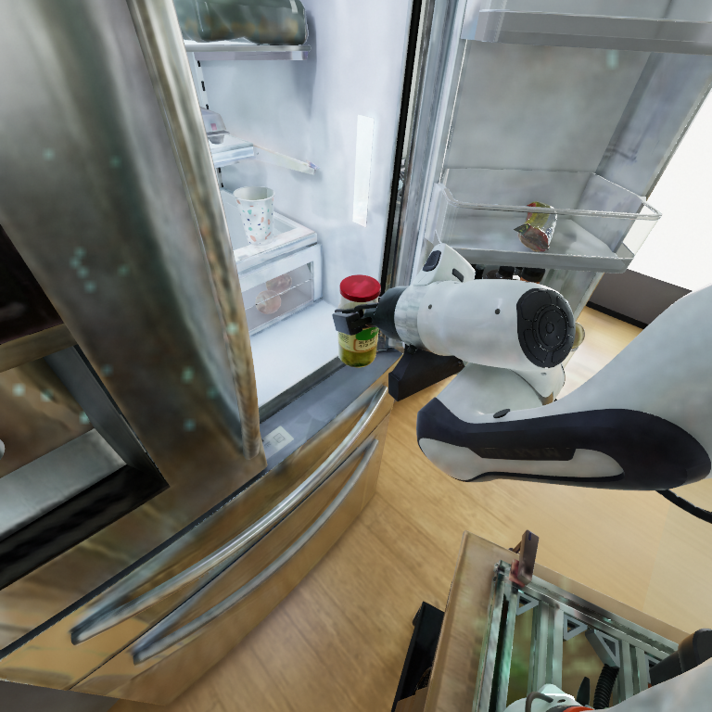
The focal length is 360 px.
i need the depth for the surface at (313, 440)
~0.771 metres
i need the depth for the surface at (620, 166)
~0.656 metres
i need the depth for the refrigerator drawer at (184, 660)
~0.913 metres
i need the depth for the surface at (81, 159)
~0.261 metres
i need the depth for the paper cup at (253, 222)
~0.802 metres
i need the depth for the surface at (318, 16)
~0.633 metres
